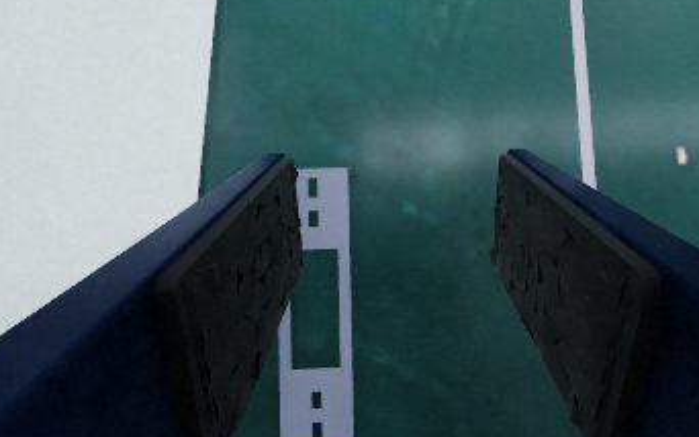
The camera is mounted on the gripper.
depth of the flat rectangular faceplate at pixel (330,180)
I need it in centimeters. Depth: 12.6 centimeters.
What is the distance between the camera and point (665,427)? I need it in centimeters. It's 3.6 centimeters away.
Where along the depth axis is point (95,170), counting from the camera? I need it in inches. 5.1 inches, roughly.
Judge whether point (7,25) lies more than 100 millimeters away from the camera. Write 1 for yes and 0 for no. 1
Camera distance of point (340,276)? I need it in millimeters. Roughly 126 millimeters.
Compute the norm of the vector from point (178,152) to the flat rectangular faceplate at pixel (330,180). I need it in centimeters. approx 4.6 centimeters
